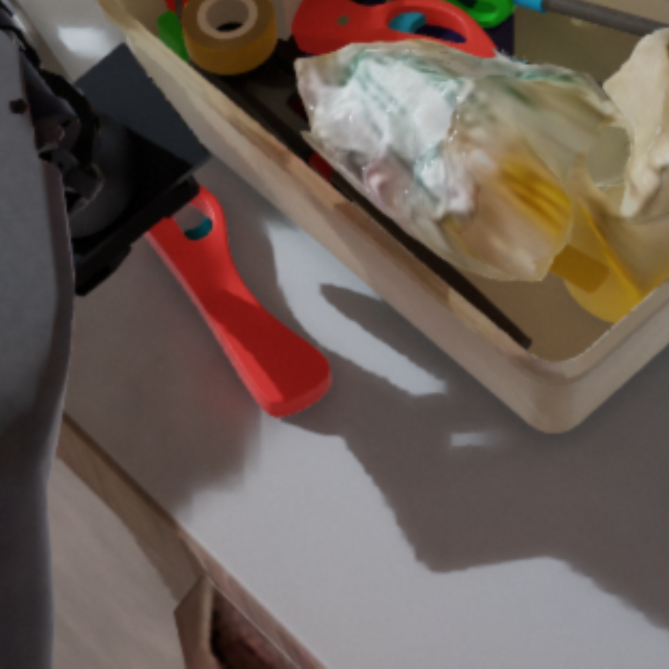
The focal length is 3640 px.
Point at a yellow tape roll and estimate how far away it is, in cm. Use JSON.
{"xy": [200, 35], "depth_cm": 166.7}
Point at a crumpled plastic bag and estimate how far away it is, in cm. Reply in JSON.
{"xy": [449, 157], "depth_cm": 155.7}
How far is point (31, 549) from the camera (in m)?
1.344
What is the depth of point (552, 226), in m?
1.576
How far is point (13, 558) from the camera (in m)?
1.334
